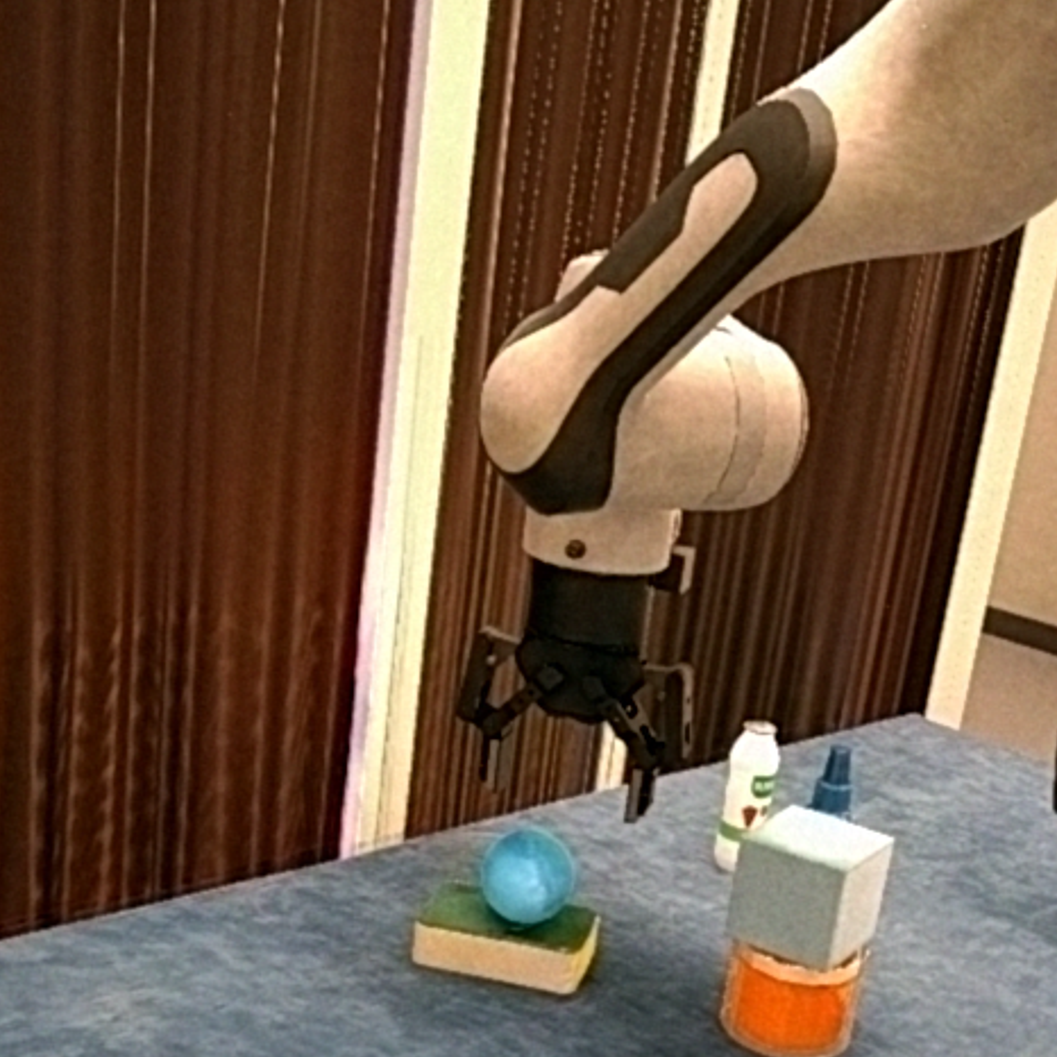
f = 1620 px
More than 30 mm wide: is that true of the blue ball @ (529, 890)?
Answer: yep
depth from camera for the pale cube @ (797, 912)
Measure in millimetres.
Answer: 972 mm from the camera.
Say the depth of the blue ball @ (529, 890). Measure in millimetres.
Answer: 1036 mm or so.
Guess how far the white drink bottle @ (740, 801) is from the lens. Measure in millimetres.
Answer: 1237 mm.
